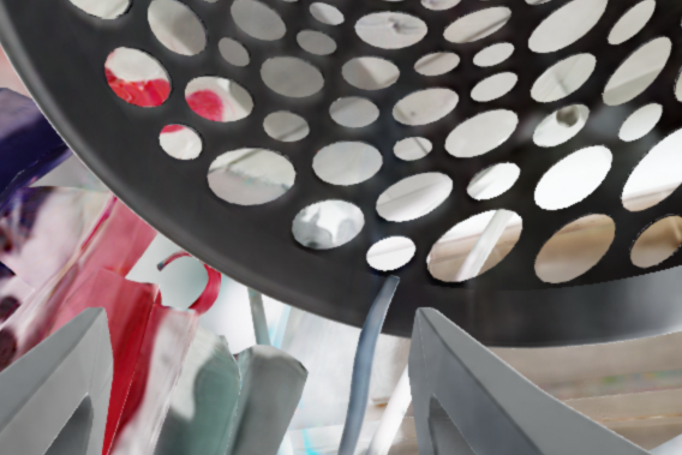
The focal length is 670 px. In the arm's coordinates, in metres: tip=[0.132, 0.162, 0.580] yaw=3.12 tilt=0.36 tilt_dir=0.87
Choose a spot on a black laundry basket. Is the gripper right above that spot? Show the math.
Black laundry basket: pixel (121, 137)
Spot straight below the gripper: above the picture
Offset right in the picture: about -0.122 m
Offset up in the picture: about -0.140 m
Picture right, in the arm's axes = (cos(yaw), sin(yaw)) = (cos(3.12), sin(3.12)) = (-1.000, 0.022)
Picture up, in the arm's axes = (-sin(yaw), cos(yaw)) = (-0.022, -1.000)
Move = offset right * picture right + offset up * picture up = -0.122 * (-1.000, 0.022) + (-0.140) * (-0.022, -1.000) = (0.125, 0.137) m
New position = tip + move = (0.132, 0.162) + (0.125, 0.137) = (0.257, 0.299) m
Distance to move = sqrt(0.125^2 + 0.137^2) = 0.185 m
Lined up (within 0.02 m)? 0.185 >= 0.02, so no
